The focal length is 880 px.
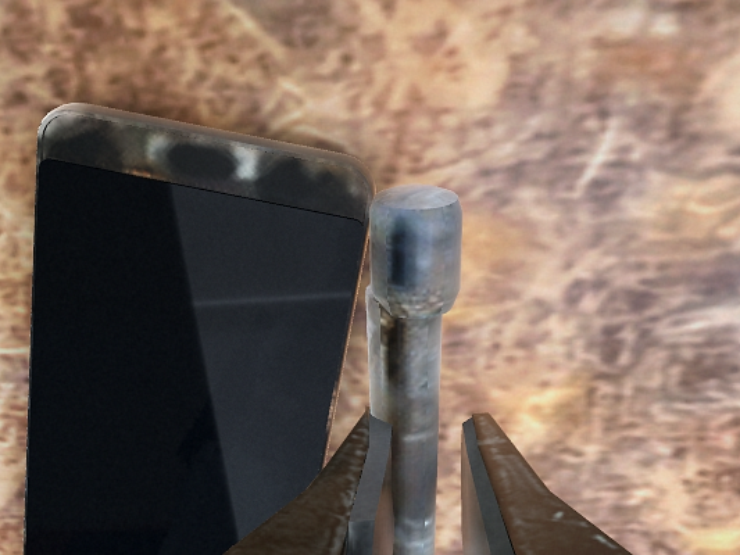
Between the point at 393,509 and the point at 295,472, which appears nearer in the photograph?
the point at 393,509

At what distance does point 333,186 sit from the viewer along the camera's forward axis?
7.08 inches

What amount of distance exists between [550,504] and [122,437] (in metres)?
0.132

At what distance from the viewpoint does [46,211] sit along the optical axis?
18.6 centimetres

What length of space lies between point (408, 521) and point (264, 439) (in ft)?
0.220

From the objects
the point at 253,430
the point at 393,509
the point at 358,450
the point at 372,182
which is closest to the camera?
the point at 358,450

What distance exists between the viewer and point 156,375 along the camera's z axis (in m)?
0.199

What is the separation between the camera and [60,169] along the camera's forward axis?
0.182m

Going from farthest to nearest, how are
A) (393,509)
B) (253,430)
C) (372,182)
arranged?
(253,430) → (372,182) → (393,509)

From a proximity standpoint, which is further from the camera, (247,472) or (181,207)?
(247,472)

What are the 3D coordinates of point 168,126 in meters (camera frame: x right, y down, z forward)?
(-0.041, -0.031, 0.178)

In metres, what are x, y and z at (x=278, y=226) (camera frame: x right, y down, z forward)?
(-0.019, -0.011, 0.183)

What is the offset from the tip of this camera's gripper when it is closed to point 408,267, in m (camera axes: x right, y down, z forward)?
(-0.003, -0.022, -0.019)

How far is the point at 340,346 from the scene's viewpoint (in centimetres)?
19.2

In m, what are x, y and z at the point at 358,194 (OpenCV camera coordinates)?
(-0.002, -0.017, 0.180)

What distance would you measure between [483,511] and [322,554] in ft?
0.069

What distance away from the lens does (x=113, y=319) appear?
19.4 centimetres

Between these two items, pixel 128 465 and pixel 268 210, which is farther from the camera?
pixel 128 465

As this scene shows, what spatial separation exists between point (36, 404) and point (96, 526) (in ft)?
0.116

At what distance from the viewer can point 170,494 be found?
0.691 feet

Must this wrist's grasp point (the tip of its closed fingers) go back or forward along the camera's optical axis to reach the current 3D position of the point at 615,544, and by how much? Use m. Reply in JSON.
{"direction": "back", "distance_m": 0.054}

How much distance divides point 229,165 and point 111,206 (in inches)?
1.07

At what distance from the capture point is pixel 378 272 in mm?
126

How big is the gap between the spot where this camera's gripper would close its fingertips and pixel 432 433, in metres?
0.005

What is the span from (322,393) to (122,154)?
0.221ft

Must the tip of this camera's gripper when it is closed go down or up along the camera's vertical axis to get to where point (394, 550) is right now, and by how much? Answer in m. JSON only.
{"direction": "down", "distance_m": 0.024}

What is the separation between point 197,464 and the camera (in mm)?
207
